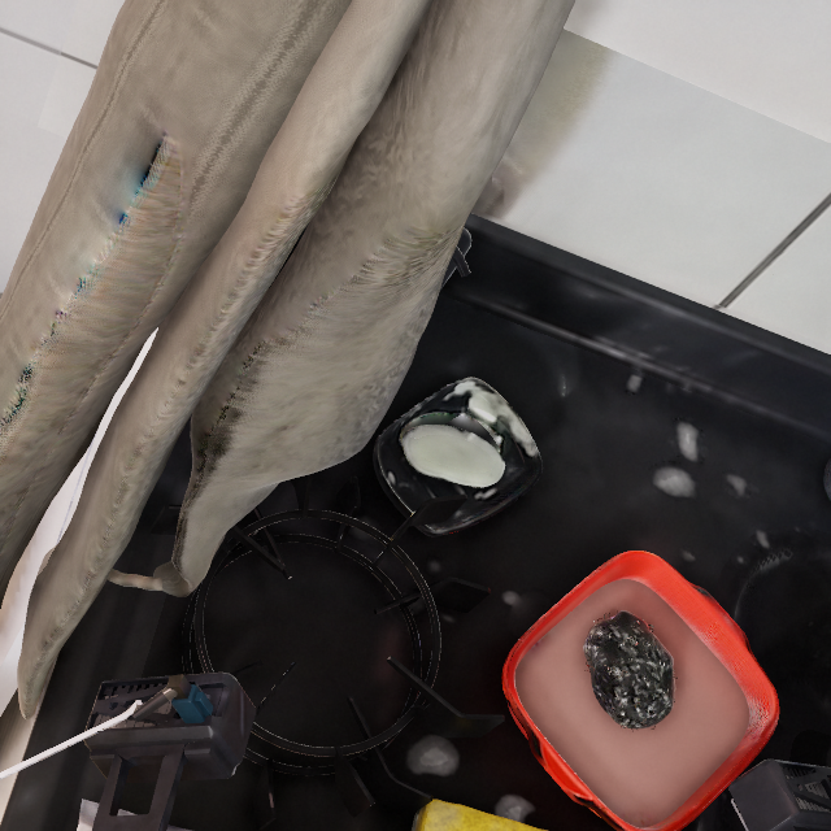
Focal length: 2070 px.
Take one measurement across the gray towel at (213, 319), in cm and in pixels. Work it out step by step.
Physical size ≈ 14.7 cm
Edge pixels: (27, 235), (392, 401)
Size in pixels = sqrt((392 - 27)^2 + (401 - 235)^2) = 401 px
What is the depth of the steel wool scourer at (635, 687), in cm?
115.8
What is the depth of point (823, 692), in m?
1.360
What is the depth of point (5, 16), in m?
1.164
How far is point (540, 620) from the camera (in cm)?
115.7
